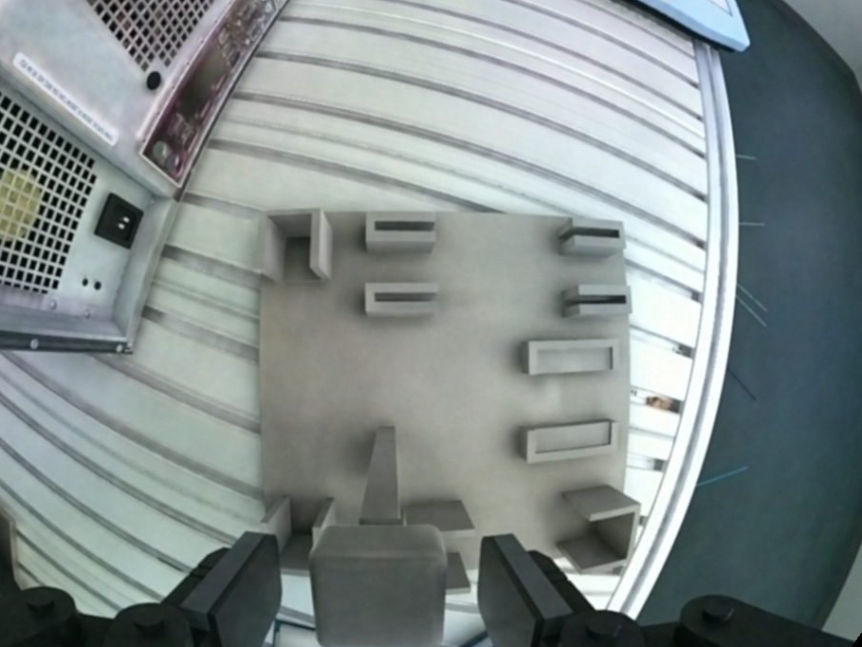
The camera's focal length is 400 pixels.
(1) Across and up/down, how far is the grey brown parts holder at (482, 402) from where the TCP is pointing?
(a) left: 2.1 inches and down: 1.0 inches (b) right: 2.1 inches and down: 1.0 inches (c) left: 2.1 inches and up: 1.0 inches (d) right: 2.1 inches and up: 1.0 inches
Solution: (d) right: 2.1 inches and up: 1.0 inches
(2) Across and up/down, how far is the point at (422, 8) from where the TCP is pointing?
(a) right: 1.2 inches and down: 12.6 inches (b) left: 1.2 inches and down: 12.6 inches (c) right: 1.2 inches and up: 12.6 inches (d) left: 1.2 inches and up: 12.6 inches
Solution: (c) right: 1.2 inches and up: 12.6 inches
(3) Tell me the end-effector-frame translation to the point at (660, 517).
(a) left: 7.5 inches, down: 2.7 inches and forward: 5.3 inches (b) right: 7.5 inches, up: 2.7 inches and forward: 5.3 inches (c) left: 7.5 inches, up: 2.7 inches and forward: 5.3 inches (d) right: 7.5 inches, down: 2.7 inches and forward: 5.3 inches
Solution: (d) right: 7.5 inches, down: 2.7 inches and forward: 5.3 inches
